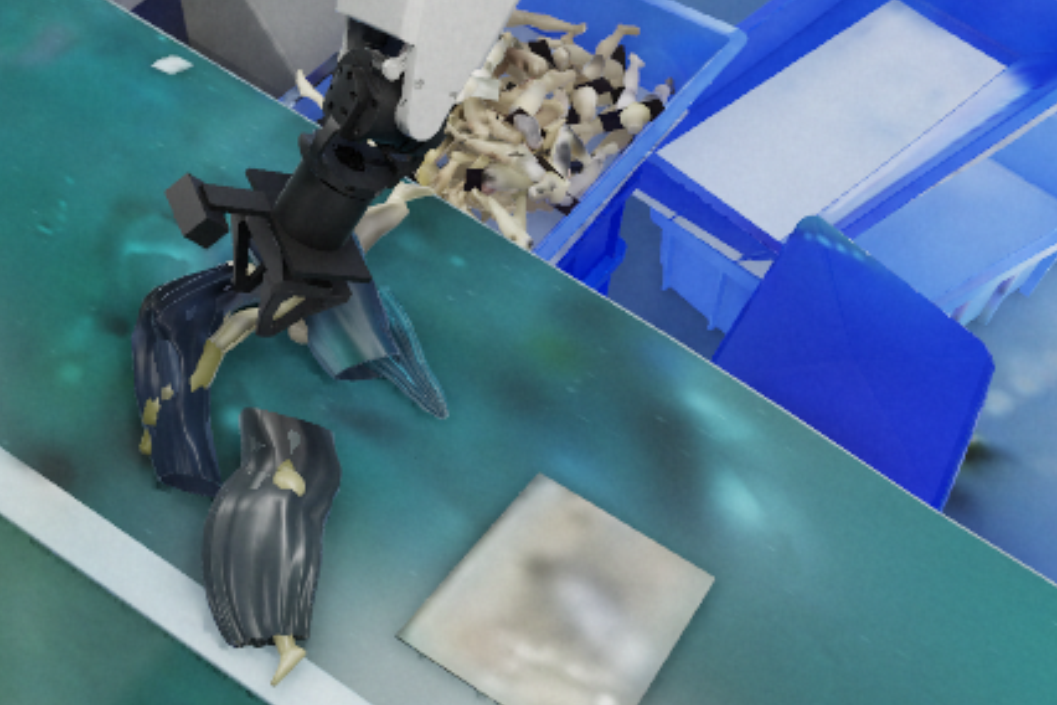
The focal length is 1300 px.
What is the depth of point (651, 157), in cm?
181.6
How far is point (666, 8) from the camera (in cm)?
173.7
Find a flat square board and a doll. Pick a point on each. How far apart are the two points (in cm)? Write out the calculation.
Flat square board: pixel (601, 597), depth ≈ 97.1 cm
Doll: pixel (169, 371), depth ≈ 97.5 cm
Offset across the image ≈ 36.4 cm
Depth offset = 97.5 - 97.1 = 0.4 cm
Distance = sqrt(offset across the image^2 + depth offset^2) = sqrt(36.4^2 + 0.4^2) = 36.4 cm
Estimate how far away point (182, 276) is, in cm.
103.5
